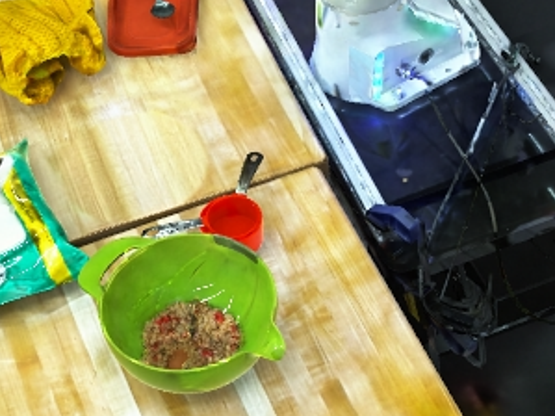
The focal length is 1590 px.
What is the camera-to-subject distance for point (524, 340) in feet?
9.536

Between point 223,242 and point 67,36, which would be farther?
point 67,36

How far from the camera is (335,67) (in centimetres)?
203.6

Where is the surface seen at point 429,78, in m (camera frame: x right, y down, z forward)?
(0.197, -0.167, 2.061)

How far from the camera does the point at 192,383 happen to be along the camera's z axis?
63.82 inches

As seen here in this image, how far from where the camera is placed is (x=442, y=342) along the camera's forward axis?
278.7 centimetres

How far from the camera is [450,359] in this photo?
289.0cm

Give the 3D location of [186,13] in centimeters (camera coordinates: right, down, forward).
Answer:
(-11.9, -25.4, 209.1)

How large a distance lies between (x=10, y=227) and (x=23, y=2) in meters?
0.403

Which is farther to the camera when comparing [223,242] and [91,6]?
[91,6]

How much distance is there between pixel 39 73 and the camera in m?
2.017

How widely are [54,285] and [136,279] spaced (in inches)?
3.98

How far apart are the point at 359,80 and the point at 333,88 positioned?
4.3 centimetres

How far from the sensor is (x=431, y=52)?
6.724 ft

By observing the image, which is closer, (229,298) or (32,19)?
(229,298)

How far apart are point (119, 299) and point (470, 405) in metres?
1.239

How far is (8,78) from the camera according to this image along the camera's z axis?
6.433ft
